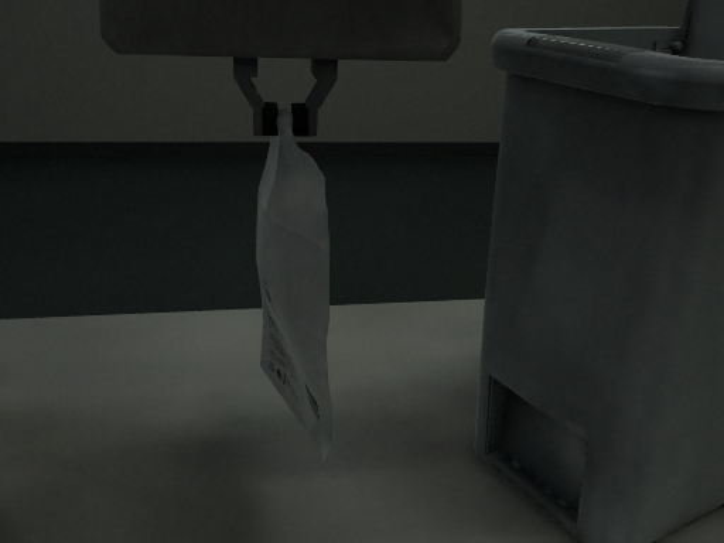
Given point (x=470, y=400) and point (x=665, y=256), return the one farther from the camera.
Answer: point (x=470, y=400)
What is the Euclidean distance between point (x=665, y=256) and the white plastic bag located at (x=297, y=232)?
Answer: roughly 216 mm
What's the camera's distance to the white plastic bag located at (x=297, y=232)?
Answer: roughly 427 mm
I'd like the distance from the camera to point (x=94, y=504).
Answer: roughly 569 mm
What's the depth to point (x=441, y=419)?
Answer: roughly 695 mm
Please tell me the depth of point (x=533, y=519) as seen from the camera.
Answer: roughly 575 mm
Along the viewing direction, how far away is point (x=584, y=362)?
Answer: roughly 515 mm
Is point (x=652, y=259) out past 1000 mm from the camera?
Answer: no
